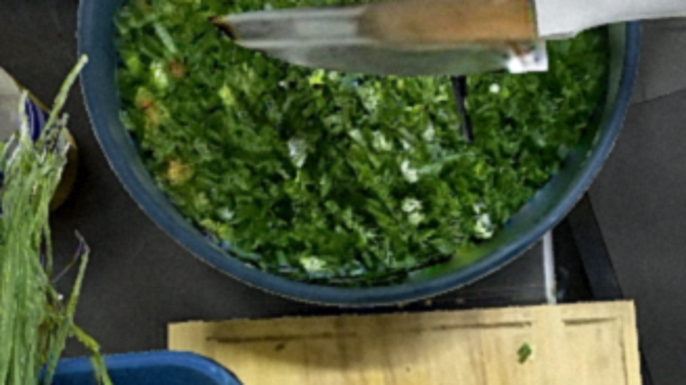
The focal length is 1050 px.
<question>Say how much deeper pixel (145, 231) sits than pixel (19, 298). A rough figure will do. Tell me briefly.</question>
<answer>Close to 31 cm.</answer>
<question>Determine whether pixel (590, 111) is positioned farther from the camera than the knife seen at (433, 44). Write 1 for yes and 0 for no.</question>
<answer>1</answer>
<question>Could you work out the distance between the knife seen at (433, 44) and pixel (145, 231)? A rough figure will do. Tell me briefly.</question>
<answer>Best guess: 34 cm.</answer>
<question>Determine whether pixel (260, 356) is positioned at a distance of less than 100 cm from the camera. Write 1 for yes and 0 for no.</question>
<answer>1</answer>
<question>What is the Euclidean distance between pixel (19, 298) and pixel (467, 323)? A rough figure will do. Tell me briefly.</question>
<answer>Somewhere around 34 cm.</answer>
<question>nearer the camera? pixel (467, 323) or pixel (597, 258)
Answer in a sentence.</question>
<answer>The closer one is pixel (467, 323).</answer>
